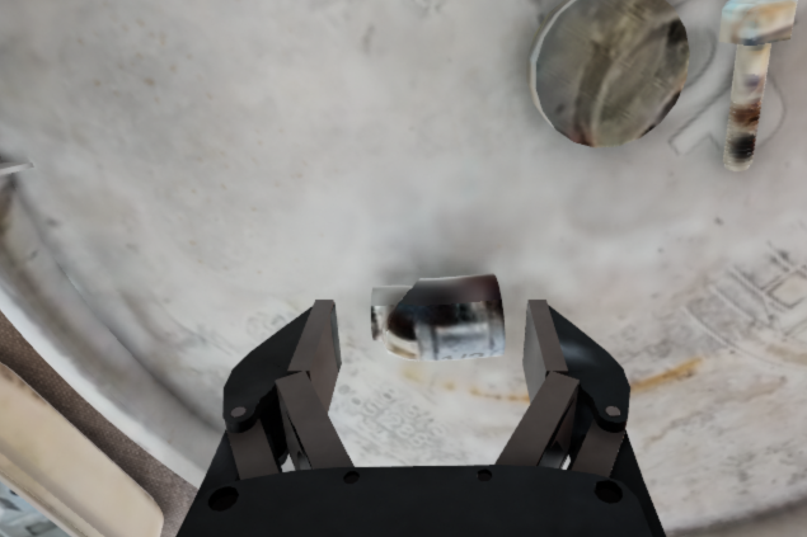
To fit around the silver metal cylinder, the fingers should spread 0.029 metres.
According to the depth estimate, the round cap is 0.154 metres from the camera.
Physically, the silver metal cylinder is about 0.046 metres in length.
